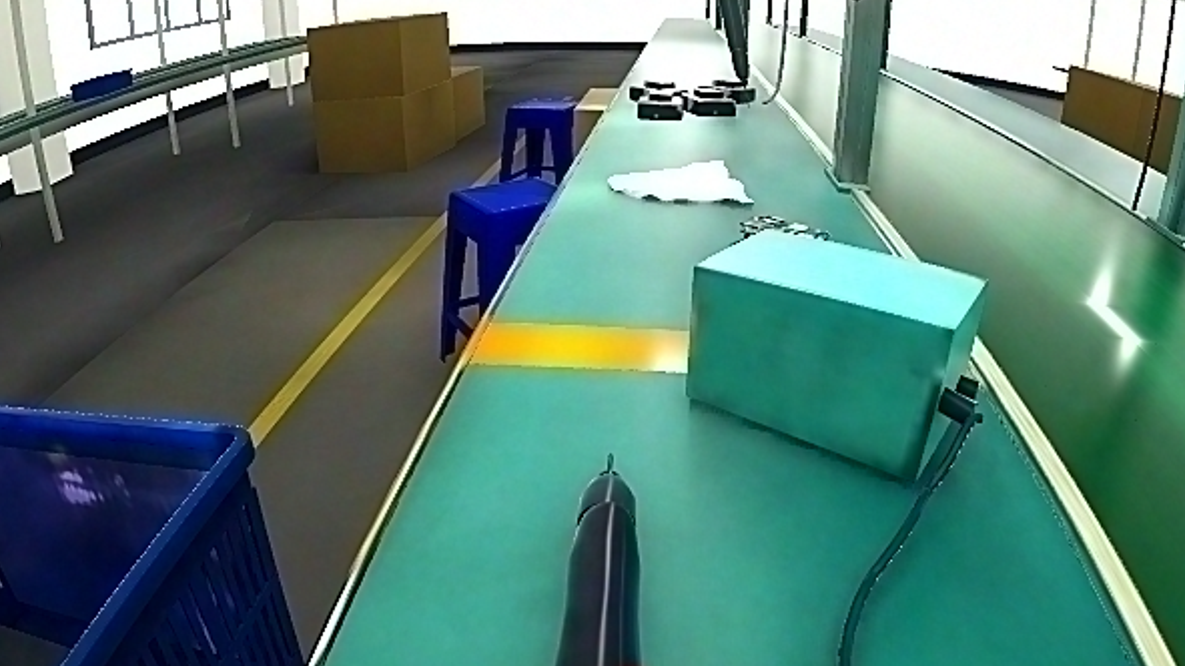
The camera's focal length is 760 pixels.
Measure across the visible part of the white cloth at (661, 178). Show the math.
Actual size ~ 16.2 cm
Endpoints: (611, 177), (741, 182)
Apparent size = sqrt((741 - 611)**2 + (182 - 177)**2) = 130 px
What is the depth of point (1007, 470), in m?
0.40
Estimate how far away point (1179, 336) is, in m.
0.59
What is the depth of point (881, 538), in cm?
35.6
